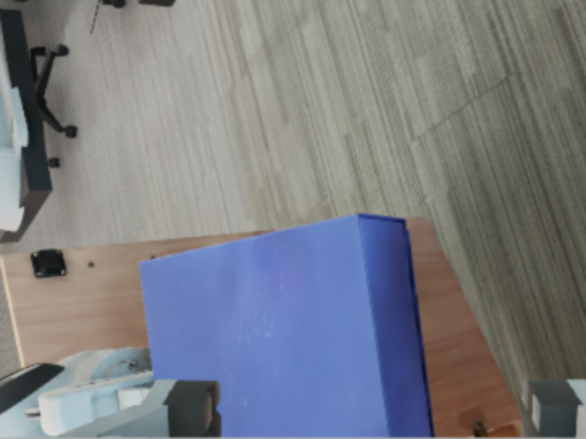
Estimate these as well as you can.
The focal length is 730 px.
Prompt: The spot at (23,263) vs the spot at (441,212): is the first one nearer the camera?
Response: yes

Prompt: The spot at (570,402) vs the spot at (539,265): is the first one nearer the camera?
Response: yes

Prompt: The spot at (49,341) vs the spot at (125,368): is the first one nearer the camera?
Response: no

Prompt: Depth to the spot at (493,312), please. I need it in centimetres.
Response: around 143.6 centimeters

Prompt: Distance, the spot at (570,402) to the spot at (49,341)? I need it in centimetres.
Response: around 97.1 centimeters

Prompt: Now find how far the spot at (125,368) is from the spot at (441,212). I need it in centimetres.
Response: around 93.4 centimeters

